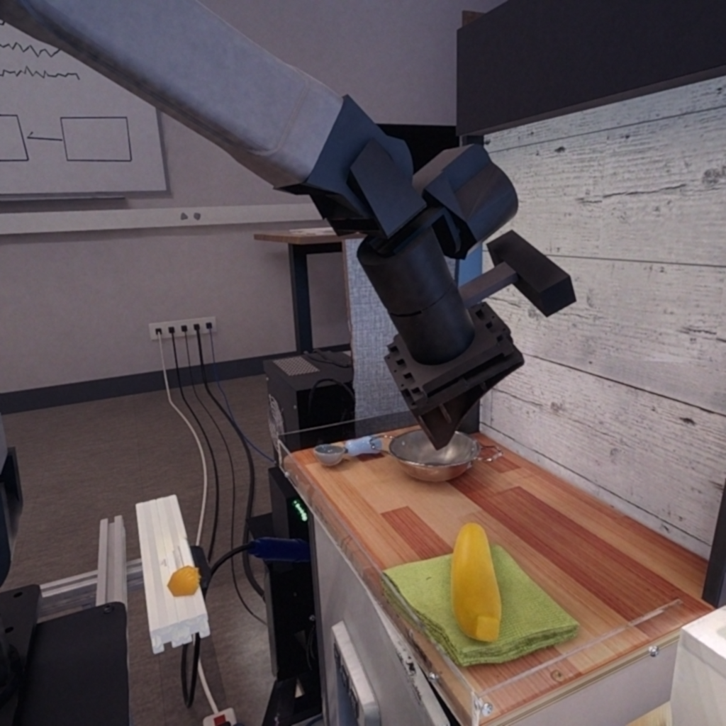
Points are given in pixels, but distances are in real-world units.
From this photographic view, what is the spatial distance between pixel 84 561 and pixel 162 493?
34.2cm

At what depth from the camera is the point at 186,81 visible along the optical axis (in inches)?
11.09

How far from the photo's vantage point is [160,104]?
0.969 ft

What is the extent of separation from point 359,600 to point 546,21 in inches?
19.78

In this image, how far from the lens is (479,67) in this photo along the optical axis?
528 millimetres

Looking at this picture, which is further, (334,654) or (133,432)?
(133,432)

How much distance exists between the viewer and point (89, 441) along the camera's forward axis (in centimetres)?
206.1

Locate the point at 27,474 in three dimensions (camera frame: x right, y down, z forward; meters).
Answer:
(-1.132, 0.377, 1.803)

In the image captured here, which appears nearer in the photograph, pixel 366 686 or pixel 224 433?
pixel 366 686

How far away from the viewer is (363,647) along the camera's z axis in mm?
445

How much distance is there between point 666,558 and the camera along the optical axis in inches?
16.54

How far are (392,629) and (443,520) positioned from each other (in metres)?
0.13

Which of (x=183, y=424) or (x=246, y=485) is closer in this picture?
(x=246, y=485)

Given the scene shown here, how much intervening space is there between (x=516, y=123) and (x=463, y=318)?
0.761ft

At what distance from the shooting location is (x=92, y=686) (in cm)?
33.1

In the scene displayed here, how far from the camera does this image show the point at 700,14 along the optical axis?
0.33 m

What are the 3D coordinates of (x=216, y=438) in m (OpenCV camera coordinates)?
(-0.557, 0.287, 2.035)
